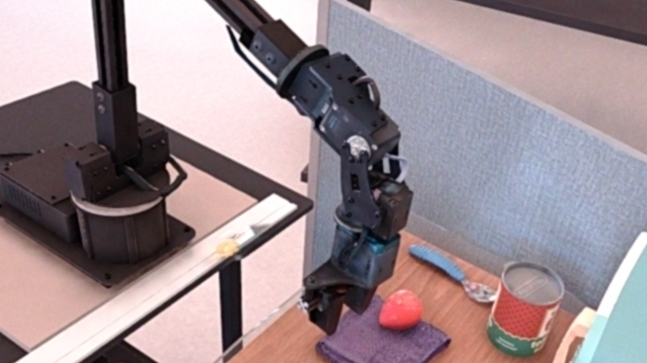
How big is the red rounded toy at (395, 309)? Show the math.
Real span ~ 4.3 cm
Edge pixels: (381, 309), (422, 309)
Span in the image = 422 - 381 = 41 px
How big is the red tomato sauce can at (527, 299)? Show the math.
Real span ~ 10.4 cm
Edge pixels: (511, 356), (538, 263)
Span in the image = sqrt((538 - 511)**2 + (356 - 263)**2) = 97 px
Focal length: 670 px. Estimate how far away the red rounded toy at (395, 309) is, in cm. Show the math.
Depth = focal length * real span / span in the image = 670 * 4.3 / 41 = 70.3 cm
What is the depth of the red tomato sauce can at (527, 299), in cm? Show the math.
Depth = focal length * real span / span in the image = 670 * 10.4 / 97 = 71.8 cm
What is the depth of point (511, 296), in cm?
68.1
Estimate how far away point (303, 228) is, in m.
1.971
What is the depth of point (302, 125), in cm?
243.0
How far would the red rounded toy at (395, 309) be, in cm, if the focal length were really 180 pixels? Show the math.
Depth = focal length * real span / span in the image = 180 * 4.3 / 41 = 18.9 cm
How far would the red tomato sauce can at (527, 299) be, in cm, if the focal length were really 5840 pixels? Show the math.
Depth = focal length * real span / span in the image = 5840 * 10.4 / 97 = 626.1 cm
